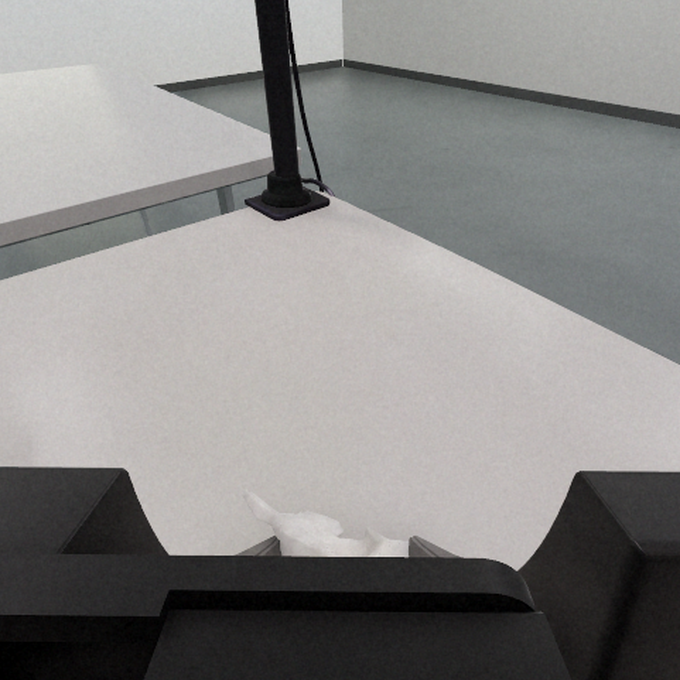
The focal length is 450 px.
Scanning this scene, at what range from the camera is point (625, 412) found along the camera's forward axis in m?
0.259

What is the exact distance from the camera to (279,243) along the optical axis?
1.377ft

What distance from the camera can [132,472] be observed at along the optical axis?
0.239 m

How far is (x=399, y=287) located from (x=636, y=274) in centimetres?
174.1

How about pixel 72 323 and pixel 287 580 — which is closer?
pixel 287 580

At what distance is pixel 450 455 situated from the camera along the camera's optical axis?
0.241 m

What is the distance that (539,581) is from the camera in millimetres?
60

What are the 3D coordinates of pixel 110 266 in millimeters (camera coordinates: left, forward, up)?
(206, 396, 69)

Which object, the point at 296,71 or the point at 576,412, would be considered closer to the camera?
the point at 576,412

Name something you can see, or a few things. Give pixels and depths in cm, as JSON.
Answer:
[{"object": "white table", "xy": [77, 149], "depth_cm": 66.6}]

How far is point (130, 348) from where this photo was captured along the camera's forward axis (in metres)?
0.312

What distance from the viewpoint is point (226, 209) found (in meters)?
0.911

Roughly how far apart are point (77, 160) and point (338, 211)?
42.8 cm

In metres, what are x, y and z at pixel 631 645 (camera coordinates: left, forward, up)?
(-0.028, 0.046, -0.029)

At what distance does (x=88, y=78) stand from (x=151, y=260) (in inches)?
44.01

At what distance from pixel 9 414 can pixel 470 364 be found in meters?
0.283

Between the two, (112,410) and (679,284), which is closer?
(112,410)

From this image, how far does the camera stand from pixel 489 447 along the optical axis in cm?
24.4
